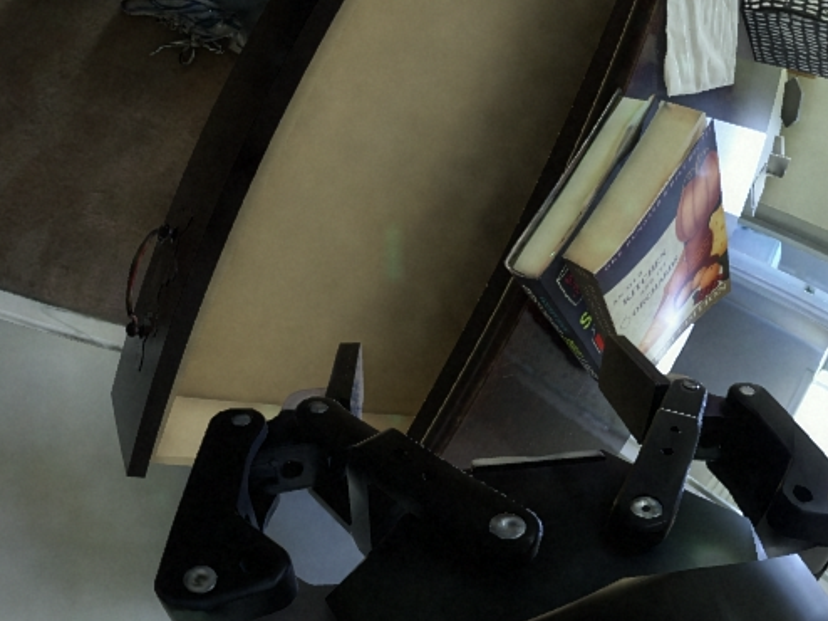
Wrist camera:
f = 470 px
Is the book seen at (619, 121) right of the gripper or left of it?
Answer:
right
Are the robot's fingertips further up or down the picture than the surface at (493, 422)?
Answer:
up
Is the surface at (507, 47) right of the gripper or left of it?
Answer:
right
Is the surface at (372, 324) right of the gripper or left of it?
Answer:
left
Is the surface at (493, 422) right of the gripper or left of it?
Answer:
right
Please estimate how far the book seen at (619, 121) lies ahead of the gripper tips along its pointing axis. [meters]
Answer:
0.125 meters
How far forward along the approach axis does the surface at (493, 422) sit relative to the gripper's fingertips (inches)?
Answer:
5.3 inches
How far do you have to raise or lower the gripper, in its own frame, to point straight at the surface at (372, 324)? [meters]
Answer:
down: 0.079 meters
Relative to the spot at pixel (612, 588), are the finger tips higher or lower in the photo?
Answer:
higher
